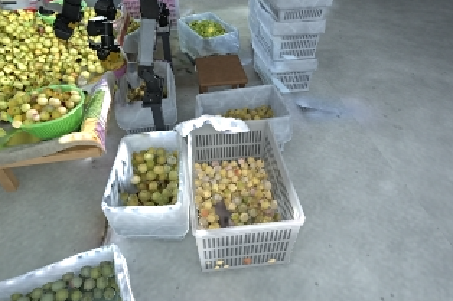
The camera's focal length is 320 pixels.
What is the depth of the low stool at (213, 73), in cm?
175.0
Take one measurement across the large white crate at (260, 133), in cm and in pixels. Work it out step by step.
Physical size ≈ 36.4 cm
Opposite edges: (189, 200), (294, 188)
Size in pixels = √((294 − 189)² + (200 − 188)²) = 106 px
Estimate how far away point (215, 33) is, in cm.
232.7
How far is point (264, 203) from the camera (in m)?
1.297
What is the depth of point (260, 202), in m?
1.332
